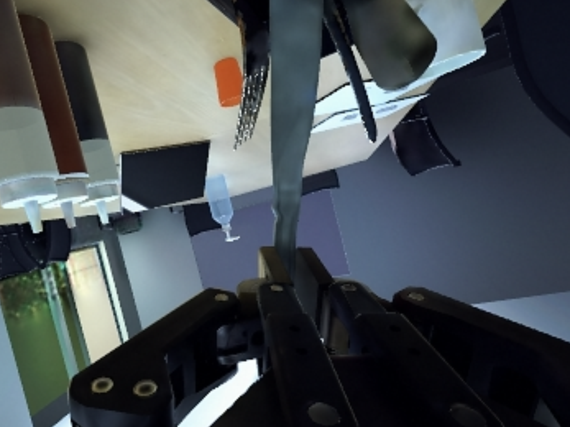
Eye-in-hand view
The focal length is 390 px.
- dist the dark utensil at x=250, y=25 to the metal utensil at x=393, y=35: 68 millimetres.
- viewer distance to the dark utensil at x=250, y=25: 193 millimetres.
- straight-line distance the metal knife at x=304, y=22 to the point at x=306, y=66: 16 millimetres.
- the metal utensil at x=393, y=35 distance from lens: 161 millimetres.
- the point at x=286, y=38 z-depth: 157 millimetres.
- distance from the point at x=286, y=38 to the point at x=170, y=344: 121 millimetres.
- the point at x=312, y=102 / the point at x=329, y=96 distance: 756 millimetres.
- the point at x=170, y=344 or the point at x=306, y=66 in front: The point at x=170, y=344.
